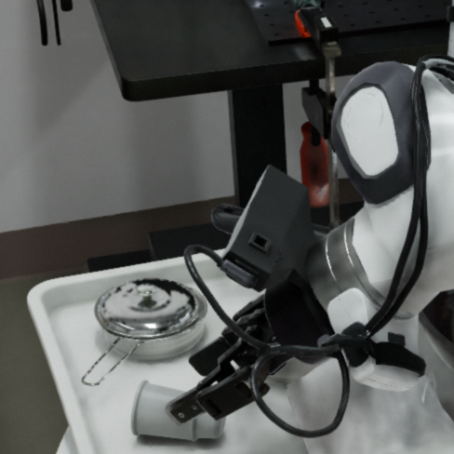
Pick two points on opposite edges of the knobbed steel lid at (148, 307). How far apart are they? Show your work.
True size ≈ 9.4 cm
Opposite edges: (94, 307), (200, 307)
Size in pixels = 200 - 94 = 106 px
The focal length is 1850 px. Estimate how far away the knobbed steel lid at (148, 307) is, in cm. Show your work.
Distance from the camera = focal length * true size / size in pixels = 1850 * 9.4 / 106 = 164.1 cm
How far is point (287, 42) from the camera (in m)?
1.820
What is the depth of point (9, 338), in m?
3.027
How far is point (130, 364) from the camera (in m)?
1.621
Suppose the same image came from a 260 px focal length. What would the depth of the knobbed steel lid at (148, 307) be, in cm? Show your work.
Distance from the camera = focal length * true size / size in pixels = 260 * 9.4 / 106 = 23.1 cm
